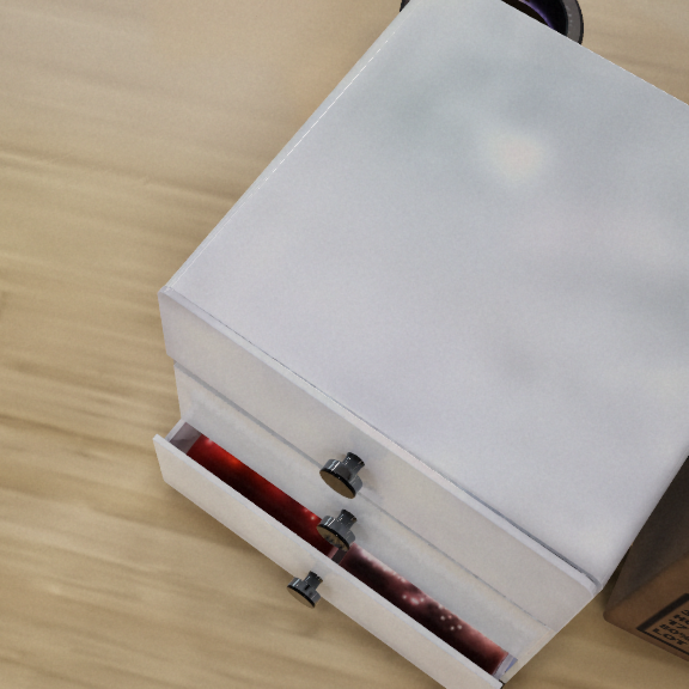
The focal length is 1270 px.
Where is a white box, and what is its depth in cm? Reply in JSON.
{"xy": [436, 232], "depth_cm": 41.2}
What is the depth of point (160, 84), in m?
0.64
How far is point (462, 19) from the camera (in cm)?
44.7
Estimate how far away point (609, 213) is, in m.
0.41
